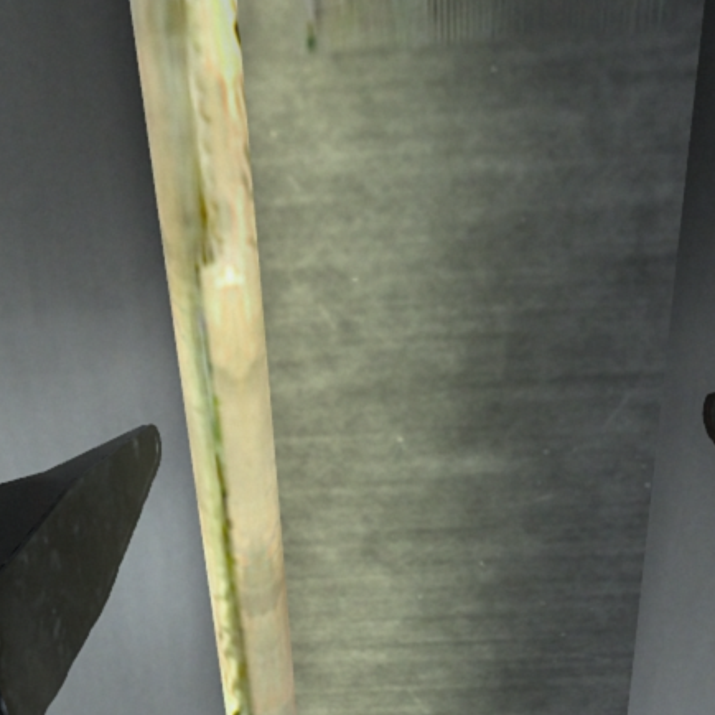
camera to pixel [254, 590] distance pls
I'd say 14.1 centimetres.

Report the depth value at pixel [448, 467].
13.8 centimetres or so.

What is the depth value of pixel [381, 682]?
It's roughly 15.8 centimetres from the lens.

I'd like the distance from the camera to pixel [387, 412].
Maybe 13.4 centimetres.

